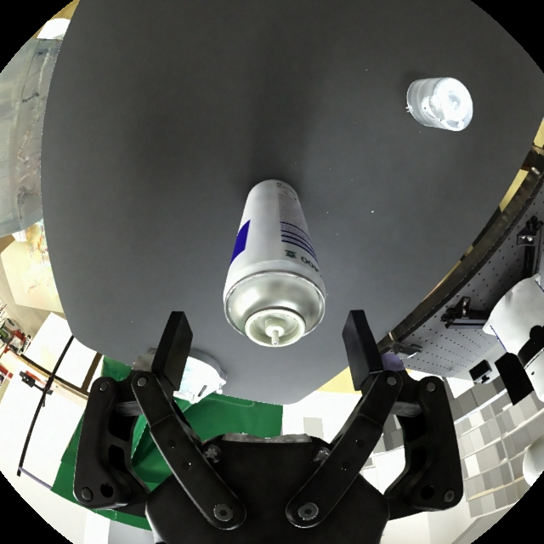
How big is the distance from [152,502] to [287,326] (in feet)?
0.35

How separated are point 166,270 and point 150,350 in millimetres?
257

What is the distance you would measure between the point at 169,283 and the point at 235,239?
0.439ft

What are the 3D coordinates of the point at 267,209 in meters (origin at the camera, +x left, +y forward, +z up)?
(0.004, 0.171, 0.047)

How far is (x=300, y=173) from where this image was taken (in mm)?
239

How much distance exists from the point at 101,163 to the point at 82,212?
87 mm

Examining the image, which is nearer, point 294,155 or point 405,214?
point 294,155

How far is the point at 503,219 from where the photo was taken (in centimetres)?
26.1

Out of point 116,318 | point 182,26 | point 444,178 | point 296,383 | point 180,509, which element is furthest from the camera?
point 296,383

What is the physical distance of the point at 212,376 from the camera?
0.47m

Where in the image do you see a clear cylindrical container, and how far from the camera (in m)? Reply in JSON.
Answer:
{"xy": [451, 99], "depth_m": 0.131}

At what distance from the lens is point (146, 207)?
0.849 ft

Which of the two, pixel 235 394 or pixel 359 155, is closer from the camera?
pixel 359 155

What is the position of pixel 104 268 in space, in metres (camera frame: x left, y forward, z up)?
(0.277, 0.316, 0.006)

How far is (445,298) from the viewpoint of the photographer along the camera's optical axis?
0.35m

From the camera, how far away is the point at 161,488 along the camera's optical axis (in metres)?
0.05

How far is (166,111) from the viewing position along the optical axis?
0.19 meters

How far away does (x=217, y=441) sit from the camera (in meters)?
0.06
